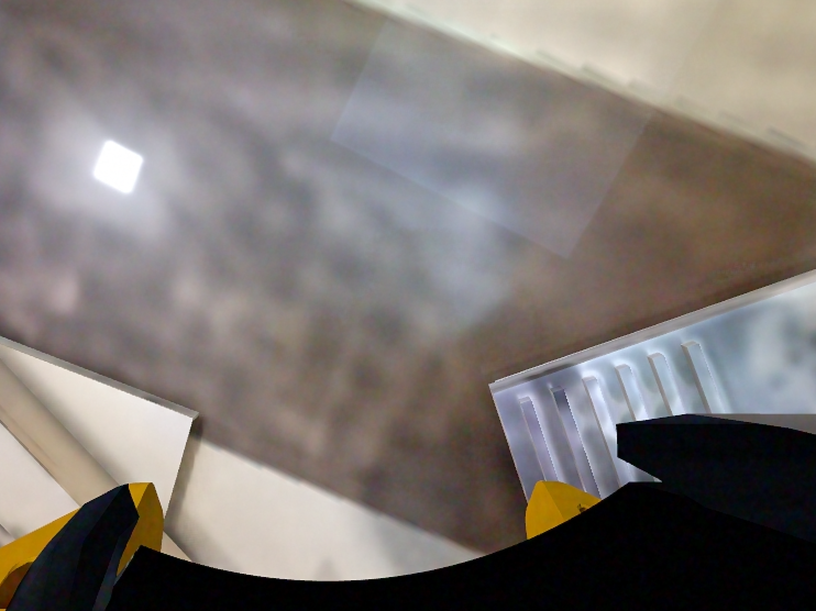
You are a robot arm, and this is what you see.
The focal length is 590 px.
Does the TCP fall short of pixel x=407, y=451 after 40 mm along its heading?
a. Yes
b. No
a
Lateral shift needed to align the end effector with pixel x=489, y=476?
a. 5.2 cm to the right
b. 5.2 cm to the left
a
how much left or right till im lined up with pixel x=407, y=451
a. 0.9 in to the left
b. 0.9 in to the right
b
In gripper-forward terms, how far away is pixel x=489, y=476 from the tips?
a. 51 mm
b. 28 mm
a
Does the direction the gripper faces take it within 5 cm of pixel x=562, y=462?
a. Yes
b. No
b
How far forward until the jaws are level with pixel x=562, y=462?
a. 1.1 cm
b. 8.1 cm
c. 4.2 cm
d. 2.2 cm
c
